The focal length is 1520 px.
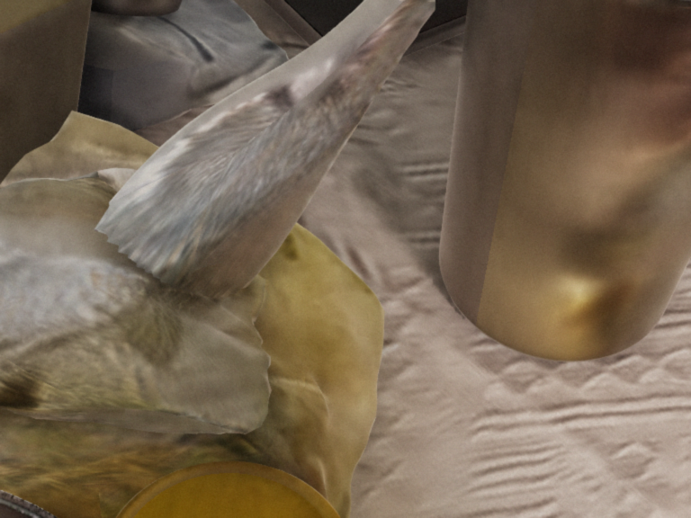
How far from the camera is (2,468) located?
1.185 ft

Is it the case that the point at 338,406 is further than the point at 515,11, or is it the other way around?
the point at 338,406

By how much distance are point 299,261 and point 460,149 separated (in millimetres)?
56

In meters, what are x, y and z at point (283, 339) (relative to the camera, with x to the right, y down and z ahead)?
(-0.017, 0.022, 0.416)

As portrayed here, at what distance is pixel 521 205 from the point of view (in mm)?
416

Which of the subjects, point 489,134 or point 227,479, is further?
point 489,134

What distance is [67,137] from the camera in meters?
0.455

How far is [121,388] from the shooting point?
365 millimetres

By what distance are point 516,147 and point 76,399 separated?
13.3 cm

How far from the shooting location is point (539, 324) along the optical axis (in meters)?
0.450

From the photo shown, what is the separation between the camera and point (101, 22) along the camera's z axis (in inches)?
19.78

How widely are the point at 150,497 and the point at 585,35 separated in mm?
150

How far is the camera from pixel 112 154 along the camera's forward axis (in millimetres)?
449

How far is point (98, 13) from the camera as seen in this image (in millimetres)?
511

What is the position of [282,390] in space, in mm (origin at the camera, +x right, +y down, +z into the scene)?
(-16, 34, 390)
